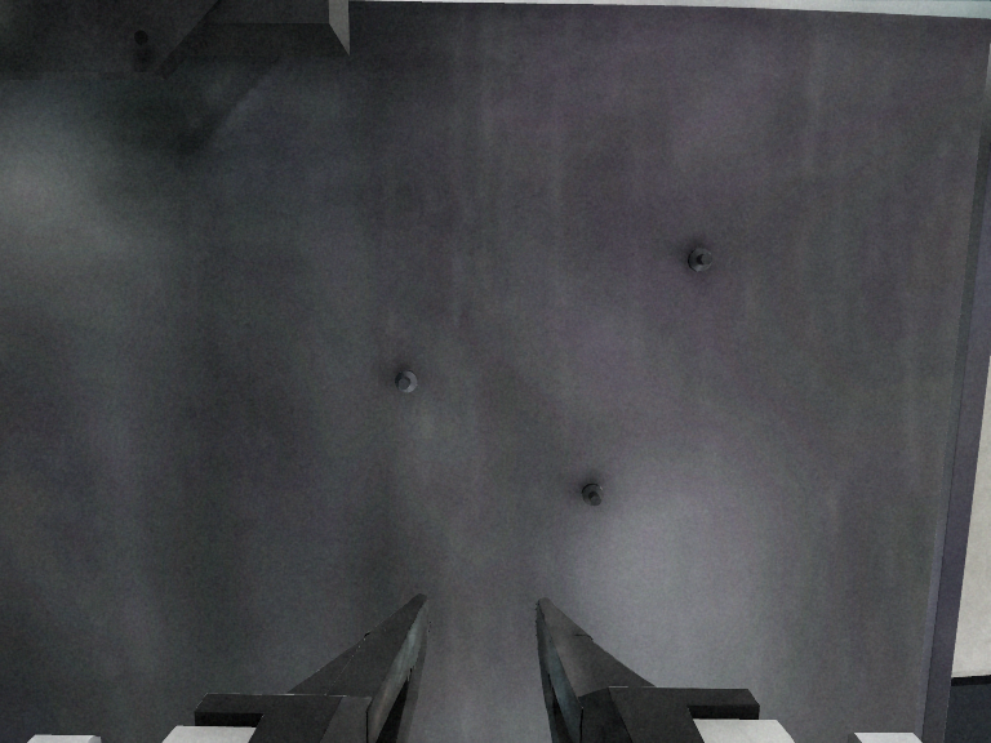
- sideways move to point column 101, row 190: left by 13.6 cm
- L/R offset from the gripper to point column 3, row 410: left by 18.0 cm
- tool tip to point column 972, row 90: 24.4 cm
- Image up/down needed from the tool axis for point column 3, row 410: up
- point column 101, row 190 forward distance from tips along the gripper's axis: 5.0 cm
